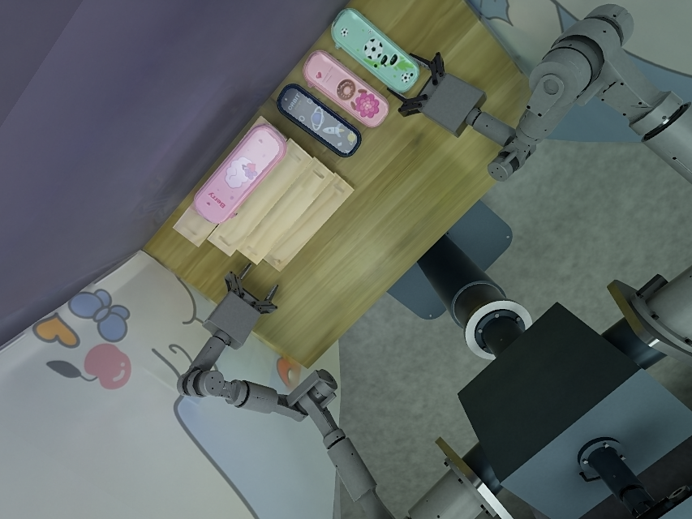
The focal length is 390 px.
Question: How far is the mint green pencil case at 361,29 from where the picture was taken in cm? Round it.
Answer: About 85 centimeters from the camera.

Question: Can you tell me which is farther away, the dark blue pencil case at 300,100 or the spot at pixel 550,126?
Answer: It's the dark blue pencil case at 300,100.

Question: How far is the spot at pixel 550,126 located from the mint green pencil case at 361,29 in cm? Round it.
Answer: 46 centimeters

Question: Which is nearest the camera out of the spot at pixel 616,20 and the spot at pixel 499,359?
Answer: The closer one is the spot at pixel 616,20.

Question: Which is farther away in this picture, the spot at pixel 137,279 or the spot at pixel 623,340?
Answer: Looks like the spot at pixel 137,279.

